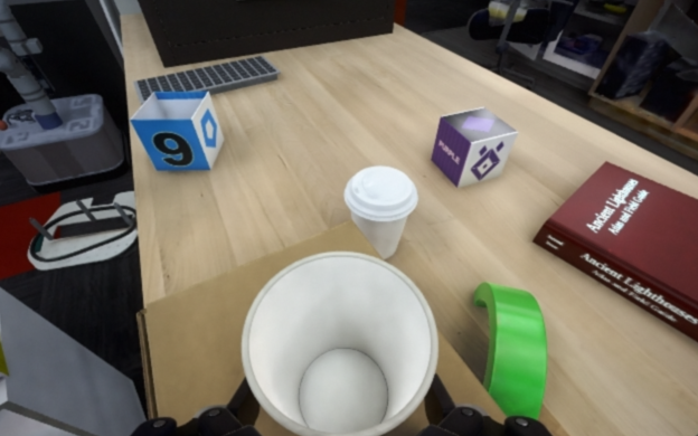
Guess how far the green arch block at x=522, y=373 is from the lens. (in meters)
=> Approximately 0.263 m.
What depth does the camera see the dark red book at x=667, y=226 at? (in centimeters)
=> 40.6 cm.
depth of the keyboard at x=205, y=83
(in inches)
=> Somewhere near 28.4 in.
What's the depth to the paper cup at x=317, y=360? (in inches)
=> Around 9.4 in.
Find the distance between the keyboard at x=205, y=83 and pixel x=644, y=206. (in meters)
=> About 0.809 m.
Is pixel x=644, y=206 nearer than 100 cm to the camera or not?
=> yes
